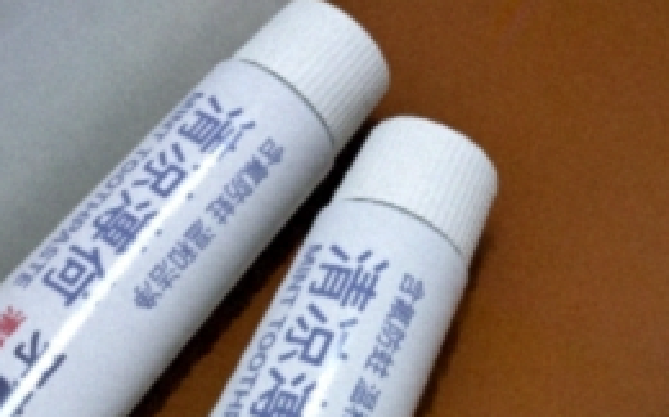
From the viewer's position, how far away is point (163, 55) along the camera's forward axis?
0.819 feet

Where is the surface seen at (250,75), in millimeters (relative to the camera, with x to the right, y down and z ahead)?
(-14, -23, 229)

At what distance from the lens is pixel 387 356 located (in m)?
0.20

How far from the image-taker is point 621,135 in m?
0.25

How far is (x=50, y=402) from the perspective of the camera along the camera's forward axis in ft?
0.67

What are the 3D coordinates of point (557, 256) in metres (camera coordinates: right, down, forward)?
(0.041, 0.009, 0.233)

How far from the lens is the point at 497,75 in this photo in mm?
262

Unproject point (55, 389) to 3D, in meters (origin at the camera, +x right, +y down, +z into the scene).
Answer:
(-0.044, 0.029, 0.205)

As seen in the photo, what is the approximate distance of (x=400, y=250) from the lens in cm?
20.3

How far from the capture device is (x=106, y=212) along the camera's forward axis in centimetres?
21.7

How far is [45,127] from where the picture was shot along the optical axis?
231mm

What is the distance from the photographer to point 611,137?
0.816 ft
